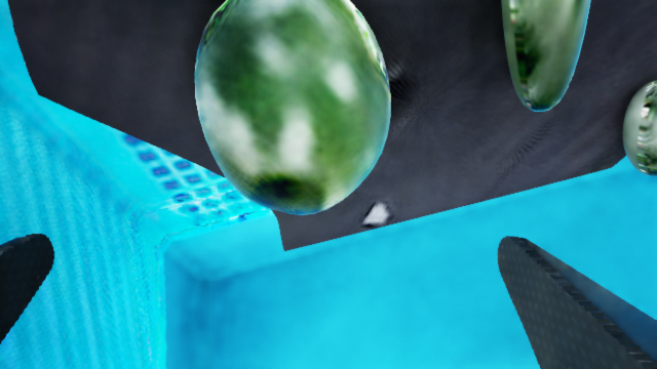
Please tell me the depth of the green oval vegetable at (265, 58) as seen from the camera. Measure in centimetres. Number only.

9.3

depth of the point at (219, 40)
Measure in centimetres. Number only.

10.0

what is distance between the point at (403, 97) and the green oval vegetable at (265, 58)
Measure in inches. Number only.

3.3

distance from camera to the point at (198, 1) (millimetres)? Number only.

119

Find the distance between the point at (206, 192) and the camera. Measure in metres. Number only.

0.182

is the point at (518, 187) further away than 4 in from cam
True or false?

true

